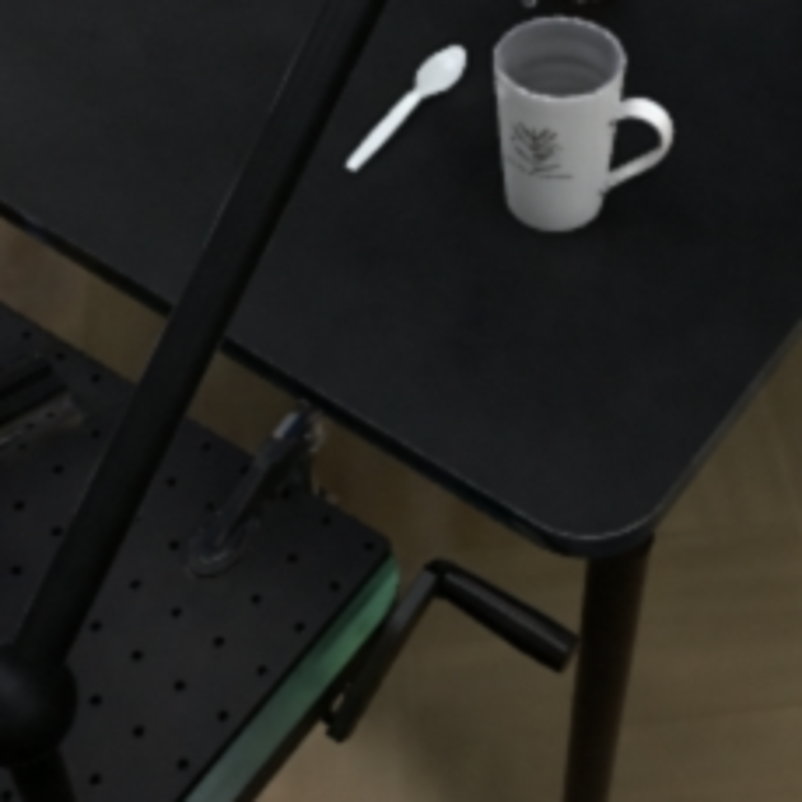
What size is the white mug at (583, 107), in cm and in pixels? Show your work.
True span ≈ 13.8 cm
Edges: (575, 17), (593, 216)
Span in pixels = √((593 − 575)² + (216 − 17)²) = 200 px
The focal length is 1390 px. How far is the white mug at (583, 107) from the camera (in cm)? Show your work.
Distance from the camera = focal length × true span ÷ span in pixels = 1390 × 13.8 ÷ 200 = 95.9 cm
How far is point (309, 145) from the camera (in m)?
0.434
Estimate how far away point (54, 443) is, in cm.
81.5
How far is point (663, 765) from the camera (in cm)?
150.4
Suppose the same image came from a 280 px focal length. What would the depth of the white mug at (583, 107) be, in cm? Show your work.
Distance from the camera = focal length × true span ÷ span in pixels = 280 × 13.8 ÷ 200 = 19.3 cm
